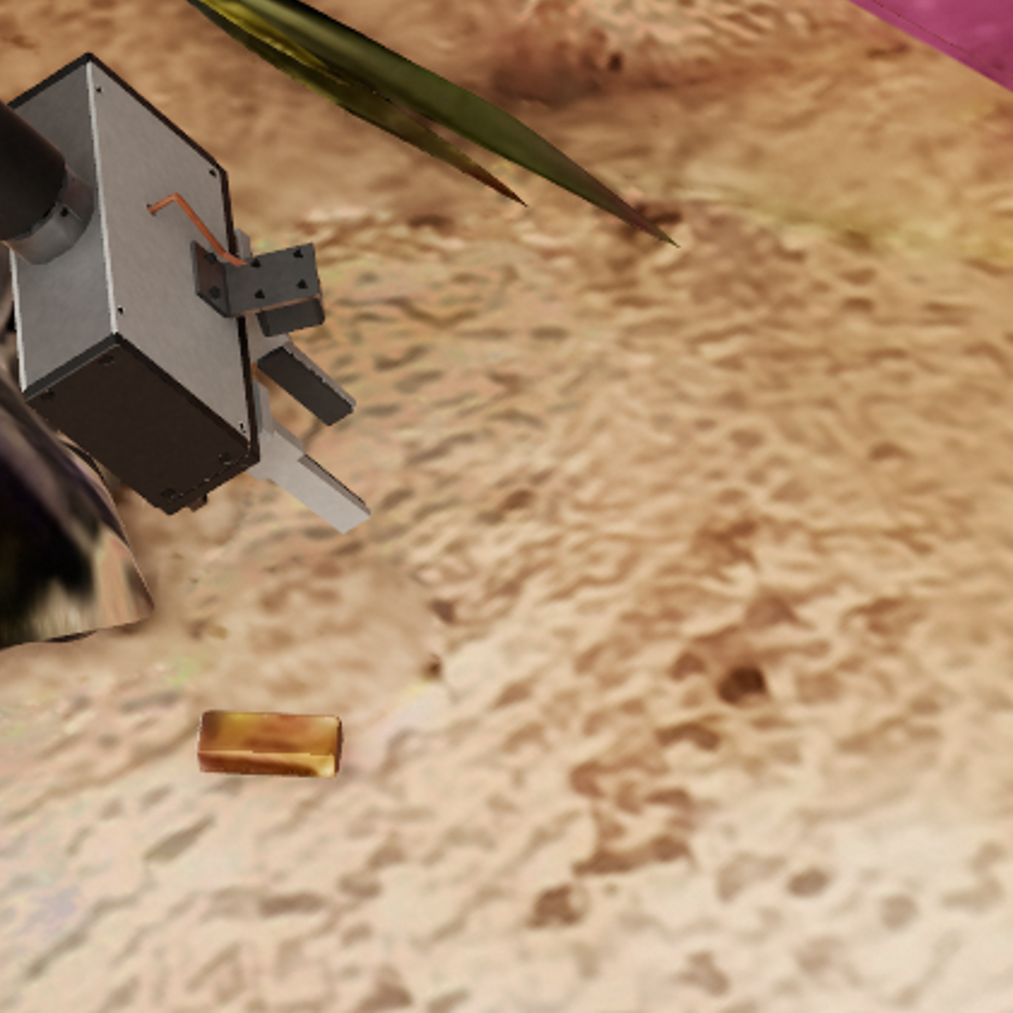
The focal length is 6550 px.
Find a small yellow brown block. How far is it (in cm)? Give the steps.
Location: (246, 737)
Edge pixels: (197, 741), (341, 747)
Span in pixels = √((341 − 197)² + (747 − 741)²) = 144 px
Real span ≈ 5.4 cm
Distance = focal length × real span / span in pixels = 6550 × 5.4 / 144 = 245.6 cm
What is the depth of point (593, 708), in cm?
248.3
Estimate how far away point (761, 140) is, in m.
2.694
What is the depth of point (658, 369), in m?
2.607
